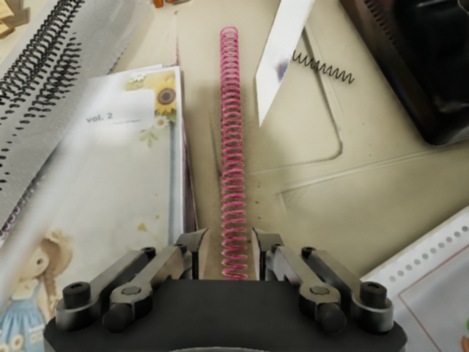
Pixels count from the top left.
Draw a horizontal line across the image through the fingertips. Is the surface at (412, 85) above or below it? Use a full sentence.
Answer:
The surface at (412, 85) appears above the fingertips in the image.
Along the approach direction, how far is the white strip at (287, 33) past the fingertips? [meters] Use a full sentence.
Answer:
The approach depth from the fingertips to the white strip is about 0.040 m.
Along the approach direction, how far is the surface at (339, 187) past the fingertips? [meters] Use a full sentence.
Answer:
The approach depth from the fingertips to the surface at (339, 187) is about 0.019 m.
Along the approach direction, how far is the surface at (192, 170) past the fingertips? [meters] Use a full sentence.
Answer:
The approach depth from the fingertips to the surface at (192, 170) is about 0.038 m.
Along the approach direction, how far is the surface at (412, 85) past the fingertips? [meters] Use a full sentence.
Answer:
The approach depth from the fingertips to the surface at (412, 85) is about 0.023 m.
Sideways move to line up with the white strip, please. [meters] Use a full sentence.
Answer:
To line the gripper up with the white strip, it needs to move 0.042 m to the right.
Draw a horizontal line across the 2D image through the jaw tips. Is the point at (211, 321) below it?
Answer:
Yes.
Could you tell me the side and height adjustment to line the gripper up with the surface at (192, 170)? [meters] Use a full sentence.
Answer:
You point straight at the surface at (192, 170) after moving 0.031 m to the left and 0.038 m up.
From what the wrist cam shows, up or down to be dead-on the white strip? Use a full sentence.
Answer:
To point straight at the white strip, the robot's hand shifts in its camera picture up.
